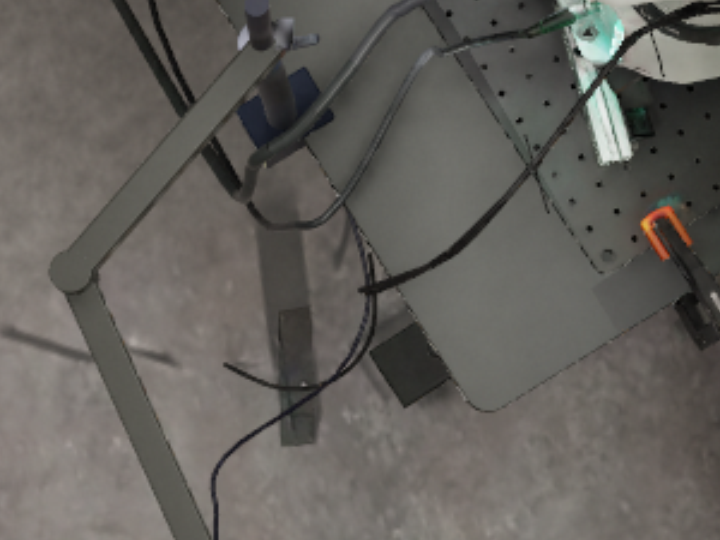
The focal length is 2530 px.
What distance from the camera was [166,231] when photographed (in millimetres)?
2774

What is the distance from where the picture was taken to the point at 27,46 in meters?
2.798

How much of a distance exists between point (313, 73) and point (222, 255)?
2.614ft

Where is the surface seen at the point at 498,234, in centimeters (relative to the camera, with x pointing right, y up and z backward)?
(10.8, 2.8, -198.2)

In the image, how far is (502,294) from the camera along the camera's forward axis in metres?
1.977

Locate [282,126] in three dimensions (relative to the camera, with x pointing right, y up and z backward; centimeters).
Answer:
(-6.0, 11.2, -196.3)

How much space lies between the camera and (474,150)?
6.526 ft

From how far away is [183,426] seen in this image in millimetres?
2749

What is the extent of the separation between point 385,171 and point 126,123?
85.2 cm

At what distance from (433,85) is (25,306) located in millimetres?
898

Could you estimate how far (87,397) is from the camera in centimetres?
275.3

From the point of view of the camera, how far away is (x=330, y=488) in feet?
8.996

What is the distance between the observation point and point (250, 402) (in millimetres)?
2753

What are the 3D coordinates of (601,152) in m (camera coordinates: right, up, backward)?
(0.186, 0.091, -1.952)

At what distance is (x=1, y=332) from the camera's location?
9.058 feet
